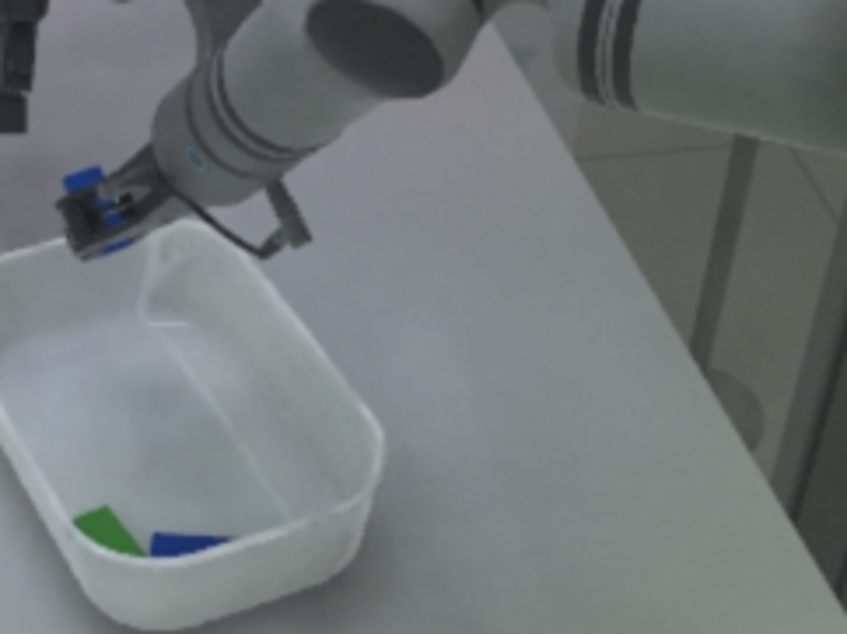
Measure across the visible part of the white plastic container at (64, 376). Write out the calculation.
Actual size ≈ 16.6 cm
Edges: (28, 491), (311, 333)
Apparent size = √((311 − 28)² + (491 − 333)²) = 324 px
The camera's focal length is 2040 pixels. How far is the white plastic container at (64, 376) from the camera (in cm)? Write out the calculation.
Distance from the camera = focal length × actual size / apparent size = 2040 × 16.6 / 324 = 104.5 cm
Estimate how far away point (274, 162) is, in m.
0.80
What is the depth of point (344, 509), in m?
0.92
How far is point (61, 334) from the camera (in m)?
1.10
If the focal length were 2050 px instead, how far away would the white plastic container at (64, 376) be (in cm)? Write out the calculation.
Distance from the camera = focal length × actual size / apparent size = 2050 × 16.6 / 324 = 105.0 cm
